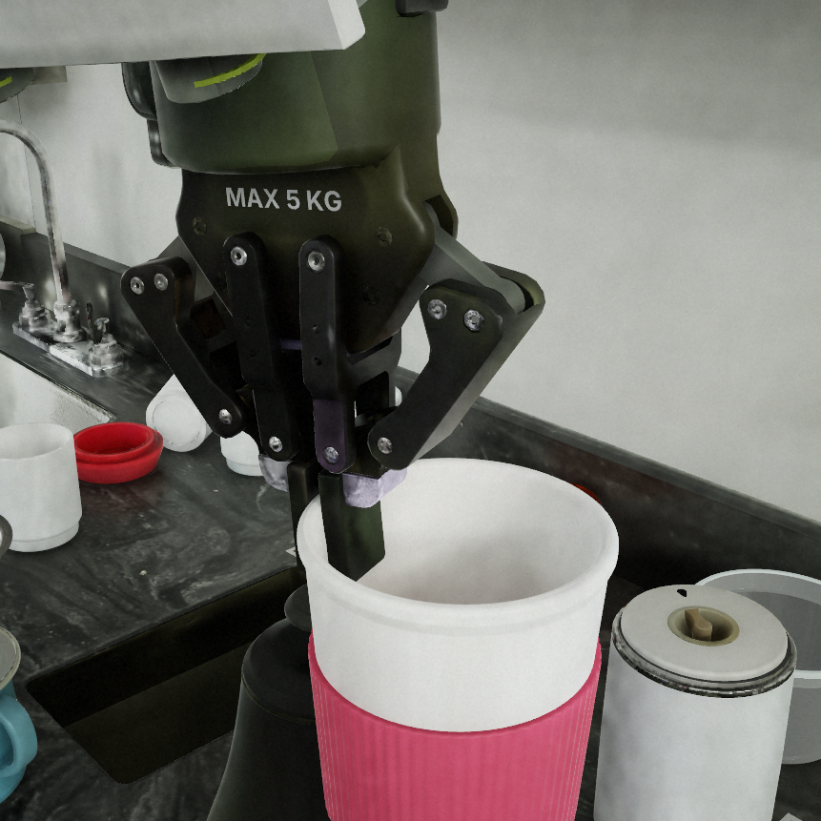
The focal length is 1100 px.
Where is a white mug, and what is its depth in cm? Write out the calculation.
Pixel: (38, 521)
Endpoints: (14, 425), (29, 551)
Size in pixels = √((29 − 14)² + (551 − 425)²) = 127 px
Real size ≈ 11.2 cm
Distance from the camera = focal length × real size ÷ size in pixels = 1100 × 11.2 ÷ 127 = 97.0 cm
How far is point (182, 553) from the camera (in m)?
0.925
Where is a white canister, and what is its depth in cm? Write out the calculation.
Pixel: (708, 790)
Endpoints: (599, 740), (780, 766)
Size in pixels = √((780 − 599)² + (766 − 740)²) = 183 px
Real size ≈ 9.1 cm
Distance from the camera = focal length × real size ÷ size in pixels = 1100 × 9.1 ÷ 183 = 54.7 cm
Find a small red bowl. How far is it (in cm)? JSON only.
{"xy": [120, 455], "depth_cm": 103.8}
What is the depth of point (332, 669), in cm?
30.6
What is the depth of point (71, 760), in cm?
69.0
